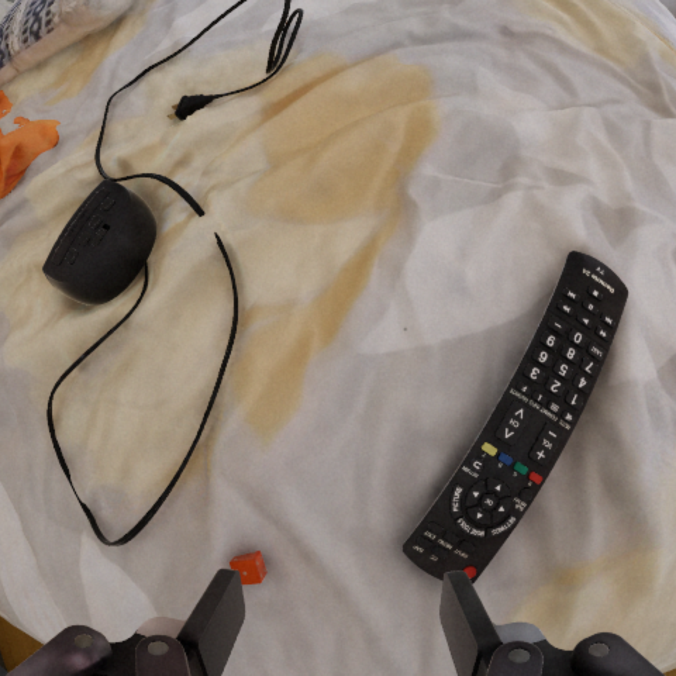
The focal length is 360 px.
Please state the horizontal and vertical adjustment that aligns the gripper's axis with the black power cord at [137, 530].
0.116 m left / 0.021 m down

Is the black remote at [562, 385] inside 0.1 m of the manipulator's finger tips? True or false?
false

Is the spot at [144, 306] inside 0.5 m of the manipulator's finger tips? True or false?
true

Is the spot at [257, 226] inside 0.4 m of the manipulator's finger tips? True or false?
true

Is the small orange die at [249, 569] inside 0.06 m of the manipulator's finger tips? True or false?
false

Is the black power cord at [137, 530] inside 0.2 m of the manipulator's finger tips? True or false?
true

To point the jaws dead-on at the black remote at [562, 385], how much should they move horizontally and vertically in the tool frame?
0.115 m right / 0.060 m up

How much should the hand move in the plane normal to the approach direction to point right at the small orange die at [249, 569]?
0.054 m left / 0.045 m down

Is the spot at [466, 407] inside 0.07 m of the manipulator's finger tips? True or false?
false

